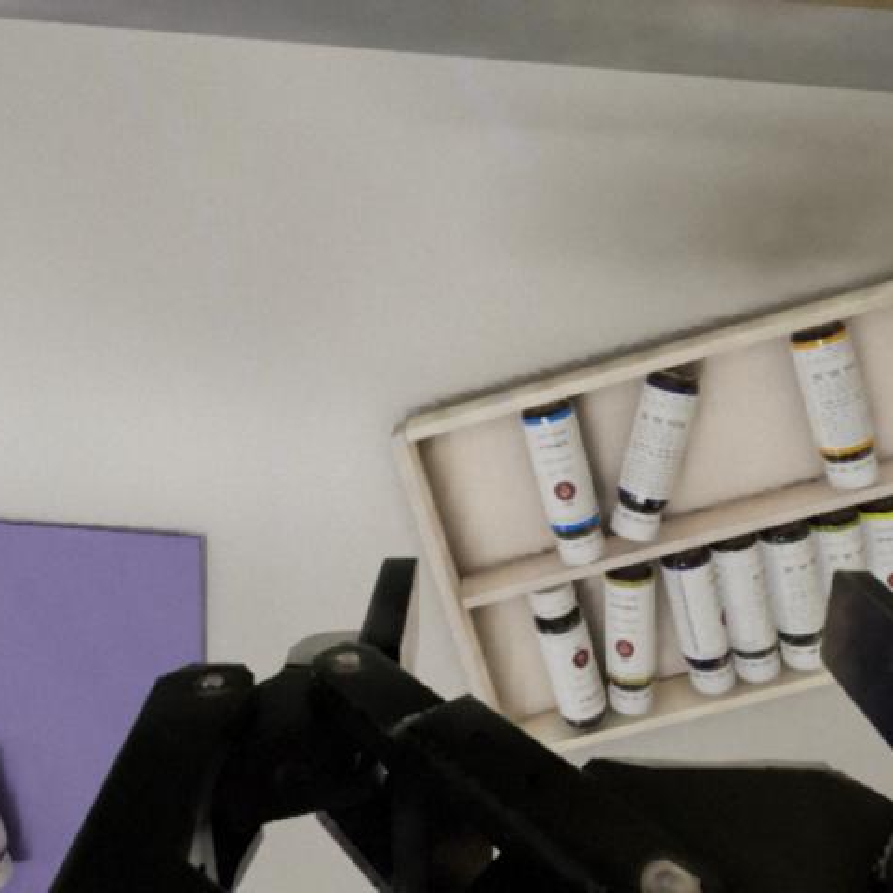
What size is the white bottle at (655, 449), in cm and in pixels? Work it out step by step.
True size ≈ 6.5 cm
Edge pixels: (639, 511), (676, 372)
Size in the image = √((676 - 639)² + (511 - 372)²) = 144 px
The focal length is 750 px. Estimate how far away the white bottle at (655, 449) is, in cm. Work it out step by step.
Distance from the camera = focal length · true size / size in the image = 750 · 6.5 / 144 = 33.9 cm
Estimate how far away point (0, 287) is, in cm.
32.9
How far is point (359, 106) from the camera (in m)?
0.32
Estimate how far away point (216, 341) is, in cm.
33.9
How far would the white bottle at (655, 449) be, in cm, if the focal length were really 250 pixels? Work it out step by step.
Distance from the camera = focal length · true size / size in the image = 250 · 6.5 / 144 = 11.3 cm
